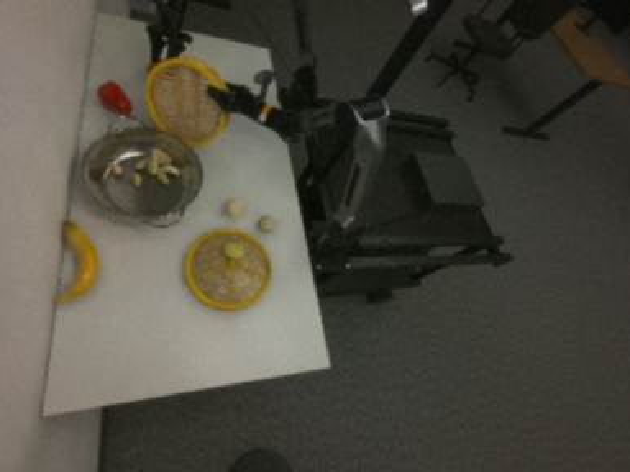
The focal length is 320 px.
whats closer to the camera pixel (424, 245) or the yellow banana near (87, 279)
yellow banana near (87, 279)

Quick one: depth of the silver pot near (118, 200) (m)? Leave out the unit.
0.759

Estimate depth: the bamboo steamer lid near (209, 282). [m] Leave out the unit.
0.740

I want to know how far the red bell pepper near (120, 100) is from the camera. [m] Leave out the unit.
0.818

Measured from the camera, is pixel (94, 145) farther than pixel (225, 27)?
nope

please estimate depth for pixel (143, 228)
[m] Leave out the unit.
0.757

